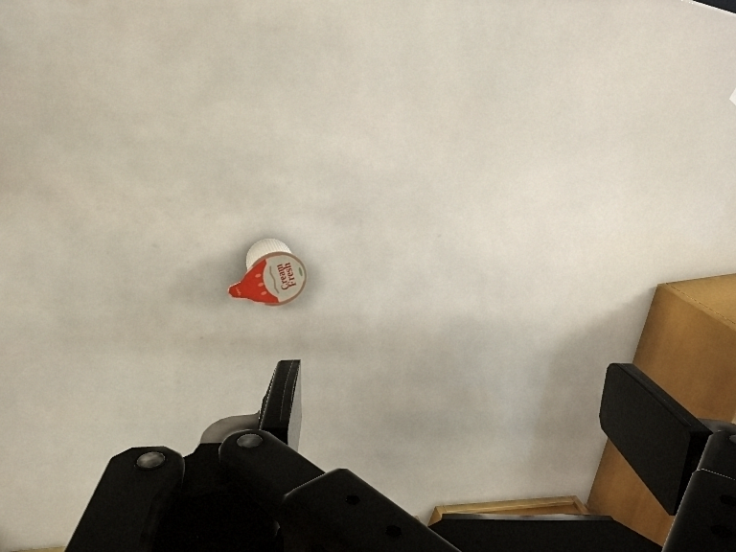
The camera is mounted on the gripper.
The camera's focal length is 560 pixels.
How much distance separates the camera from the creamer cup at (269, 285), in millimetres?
317
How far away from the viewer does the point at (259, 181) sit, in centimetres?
31.8
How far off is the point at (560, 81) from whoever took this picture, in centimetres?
35.3
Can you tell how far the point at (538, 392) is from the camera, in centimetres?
48.0
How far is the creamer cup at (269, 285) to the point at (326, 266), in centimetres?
5.1
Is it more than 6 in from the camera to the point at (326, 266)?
Yes
